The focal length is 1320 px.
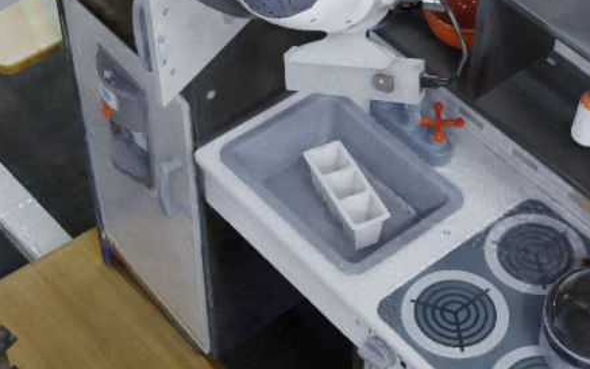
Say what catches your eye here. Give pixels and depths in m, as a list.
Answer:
- three-compartment container [330, 164]: 1.629 m
- fridge door [119, 102]: 1.647 m
- white shaker [589, 114]: 1.273 m

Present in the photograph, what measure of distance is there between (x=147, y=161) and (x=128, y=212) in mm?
164

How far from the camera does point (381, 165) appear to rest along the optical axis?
1619 mm

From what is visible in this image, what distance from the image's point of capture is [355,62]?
1202 mm

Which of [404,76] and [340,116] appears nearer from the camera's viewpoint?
[404,76]

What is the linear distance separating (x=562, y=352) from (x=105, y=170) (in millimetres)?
815

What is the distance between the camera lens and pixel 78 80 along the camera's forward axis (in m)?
1.81

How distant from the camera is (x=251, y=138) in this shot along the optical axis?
1596 mm

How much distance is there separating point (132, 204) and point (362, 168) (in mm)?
387

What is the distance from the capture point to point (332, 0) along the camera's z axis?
106.5 cm

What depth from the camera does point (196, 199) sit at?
5.489 ft

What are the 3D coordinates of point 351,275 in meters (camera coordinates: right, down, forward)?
(0.063, 0.100, 1.458)

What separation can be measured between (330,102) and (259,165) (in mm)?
119

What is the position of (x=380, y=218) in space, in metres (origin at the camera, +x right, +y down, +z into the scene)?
(0.099, 0.039, 1.534)

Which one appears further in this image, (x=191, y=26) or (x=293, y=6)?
(x=191, y=26)

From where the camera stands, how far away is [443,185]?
1.54 m

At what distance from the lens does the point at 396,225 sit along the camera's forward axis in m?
1.60

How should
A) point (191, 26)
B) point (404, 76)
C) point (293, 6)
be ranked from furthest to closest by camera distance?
point (191, 26), point (404, 76), point (293, 6)
